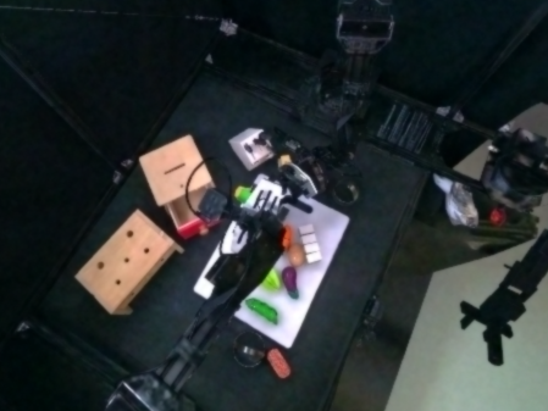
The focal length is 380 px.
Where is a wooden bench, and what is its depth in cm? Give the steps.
Location: (103, 262)
Edge pixels: (105, 242), (147, 281)
Span in pixels = √((147 − 105)² + (281 − 242)²) = 57 px
Real span ≈ 13.7 cm
Depth = focal length × real span / span in pixels = 380 × 13.7 / 57 = 91.3 cm
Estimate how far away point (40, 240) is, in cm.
91.9
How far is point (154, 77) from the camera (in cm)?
105.6
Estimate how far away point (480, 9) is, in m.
0.809
